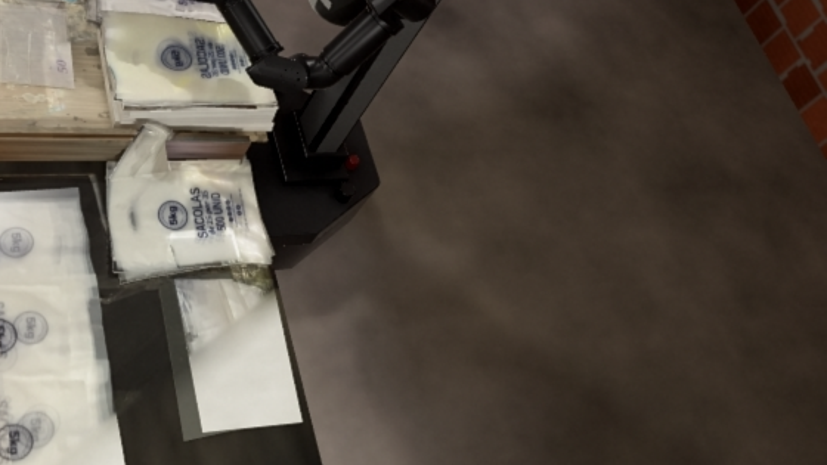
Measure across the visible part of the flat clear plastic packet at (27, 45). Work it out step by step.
True size ≈ 16.1 cm
Edges: (0, 45), (70, 45)
Apparent size = 70 - 0 = 70 px
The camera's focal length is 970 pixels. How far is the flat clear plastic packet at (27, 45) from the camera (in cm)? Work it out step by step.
Distance = focal length · true size / apparent size = 970 · 16.1 / 70 = 223.1 cm
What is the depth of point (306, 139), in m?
2.930
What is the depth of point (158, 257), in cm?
212.5
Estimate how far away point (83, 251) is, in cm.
206.8
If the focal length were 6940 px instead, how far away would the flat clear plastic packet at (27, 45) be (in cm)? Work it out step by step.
Distance = focal length · true size / apparent size = 6940 · 16.1 / 70 = 1596.2 cm
